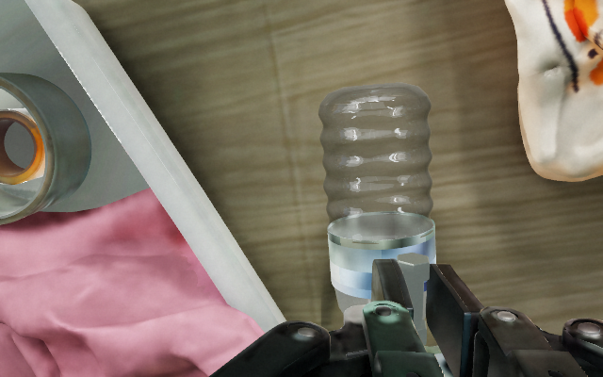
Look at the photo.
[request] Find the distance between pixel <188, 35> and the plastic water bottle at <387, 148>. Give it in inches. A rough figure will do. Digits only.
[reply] 6
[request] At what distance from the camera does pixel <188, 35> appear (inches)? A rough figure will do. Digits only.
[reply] 12
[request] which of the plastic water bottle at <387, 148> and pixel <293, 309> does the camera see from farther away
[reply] pixel <293, 309>
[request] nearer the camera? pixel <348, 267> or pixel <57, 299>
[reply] pixel <57, 299>
